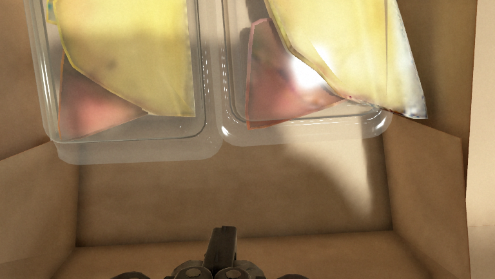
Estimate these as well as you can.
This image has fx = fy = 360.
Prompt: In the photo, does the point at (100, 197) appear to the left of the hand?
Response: yes

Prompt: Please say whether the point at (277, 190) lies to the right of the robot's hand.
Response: yes

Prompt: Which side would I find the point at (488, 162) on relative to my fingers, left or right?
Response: right

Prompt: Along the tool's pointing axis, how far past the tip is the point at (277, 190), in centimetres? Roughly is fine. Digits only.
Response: 7

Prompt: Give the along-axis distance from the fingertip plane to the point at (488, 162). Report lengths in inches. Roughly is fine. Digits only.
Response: 3

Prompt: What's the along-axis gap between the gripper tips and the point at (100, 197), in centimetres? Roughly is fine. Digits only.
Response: 7

